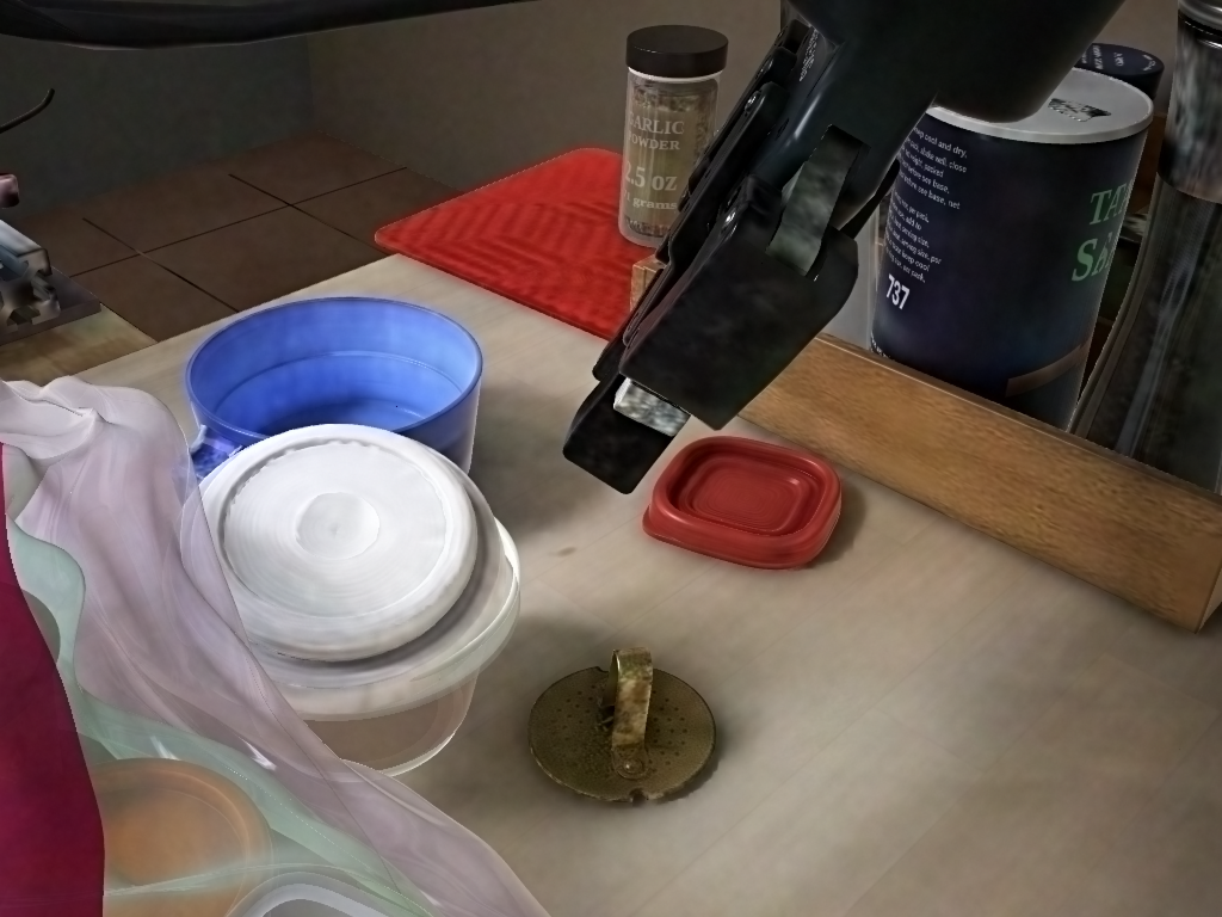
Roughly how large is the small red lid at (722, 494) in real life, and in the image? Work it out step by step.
Physical size ≈ 6.8 cm
Edges: (659, 477), (834, 526)
Size in the image = √((834 − 659)² + (526 − 477)²) = 182 px
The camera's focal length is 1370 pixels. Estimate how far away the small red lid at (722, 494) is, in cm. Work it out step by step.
Distance from the camera = focal length × physical size / size in the image = 1370 × 6.8 / 182 = 51.2 cm
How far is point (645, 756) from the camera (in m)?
0.413
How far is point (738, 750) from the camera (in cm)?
42.2
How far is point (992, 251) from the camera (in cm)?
48.1
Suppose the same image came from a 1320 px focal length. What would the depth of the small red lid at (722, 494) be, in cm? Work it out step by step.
Distance from the camera = focal length × physical size / size in the image = 1320 × 6.8 / 182 = 49.3 cm
